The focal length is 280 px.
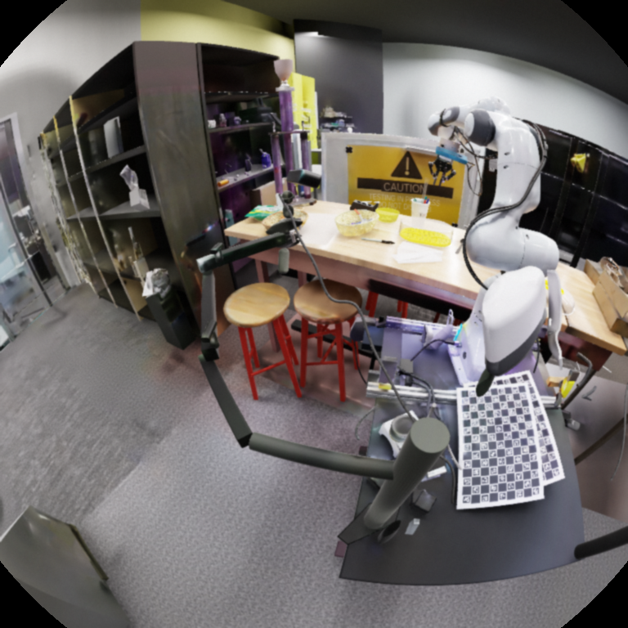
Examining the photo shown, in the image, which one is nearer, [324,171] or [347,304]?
[347,304]

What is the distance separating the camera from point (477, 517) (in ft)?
1.254

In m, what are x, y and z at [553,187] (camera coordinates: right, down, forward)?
(1.769, -0.931, 1.327)

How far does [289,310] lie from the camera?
2324 millimetres

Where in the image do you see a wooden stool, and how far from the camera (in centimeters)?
[274,299], 131.3 centimeters

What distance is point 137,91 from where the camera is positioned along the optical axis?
875 millimetres

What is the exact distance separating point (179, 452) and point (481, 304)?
5.245ft

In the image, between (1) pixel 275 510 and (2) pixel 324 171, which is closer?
(1) pixel 275 510

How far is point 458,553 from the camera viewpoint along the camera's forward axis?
1.087ft

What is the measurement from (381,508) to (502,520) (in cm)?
33.3

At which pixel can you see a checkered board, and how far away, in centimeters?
(497,464), 43.7 centimeters

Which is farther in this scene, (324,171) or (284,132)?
(324,171)

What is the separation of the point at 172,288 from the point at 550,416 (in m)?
2.079

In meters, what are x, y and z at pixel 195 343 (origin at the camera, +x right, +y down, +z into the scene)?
(-0.935, 0.230, 2.036)

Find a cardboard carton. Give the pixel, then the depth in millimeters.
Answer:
(617, 306), 560 millimeters

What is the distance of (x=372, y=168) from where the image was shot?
183.3 centimetres

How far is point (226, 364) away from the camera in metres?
1.858

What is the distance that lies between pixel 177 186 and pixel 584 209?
285.2 cm

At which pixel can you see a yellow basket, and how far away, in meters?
(348, 232), 1.104 meters

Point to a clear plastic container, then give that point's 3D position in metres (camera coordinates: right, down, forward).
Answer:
(434, 231), at (0.491, -0.335, 1.015)

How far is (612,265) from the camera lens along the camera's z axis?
70.6cm

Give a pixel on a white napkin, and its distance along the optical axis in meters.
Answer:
(405, 248), 1.033 meters

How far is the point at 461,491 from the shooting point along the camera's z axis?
0.427 m
